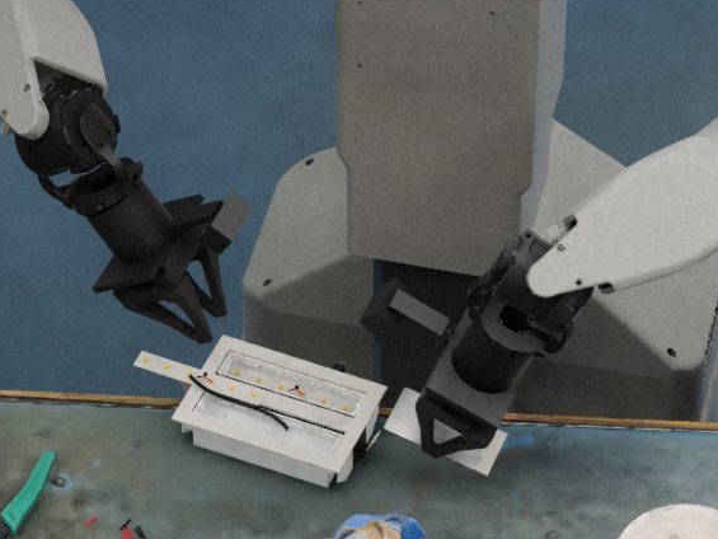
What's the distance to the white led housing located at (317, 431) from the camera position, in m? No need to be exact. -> about 3.3 m
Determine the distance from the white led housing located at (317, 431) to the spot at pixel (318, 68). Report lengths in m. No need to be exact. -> about 1.6 m
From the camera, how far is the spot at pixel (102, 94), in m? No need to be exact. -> about 3.2 m
